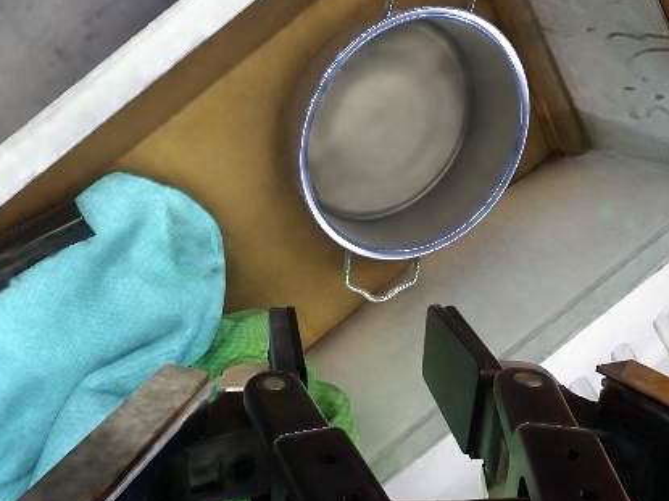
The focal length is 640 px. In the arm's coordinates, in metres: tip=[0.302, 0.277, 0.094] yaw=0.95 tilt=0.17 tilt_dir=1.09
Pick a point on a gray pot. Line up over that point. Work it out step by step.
Gray pot: at (387, 176)
Where the gripper would land: (271, 229)
Error right in the image ≈ 0.054 m
Error up in the image ≈ 0.021 m
Image right, in the arm's axes = (cos(yaw), sin(yaw)) = (cos(0.95), sin(0.95)) = (0.582, 0.813)
Image up, in the arm's axes = (-sin(yaw), cos(yaw)) = (-0.813, 0.582)
Move = error right × image right + error up × image up = 0.054 × (0.582, 0.813) + 0.021 × (-0.813, 0.582) = (0.014, 0.056) m
Target = tip + move = (0.302, 0.277) + (0.014, 0.056) = (0.316, 0.333) m
Length of the move = √(0.014² + 0.056²) = 0.058 m
Lined up before moving (within 0.02 m)? 0.058 ≥ 0.02, so no
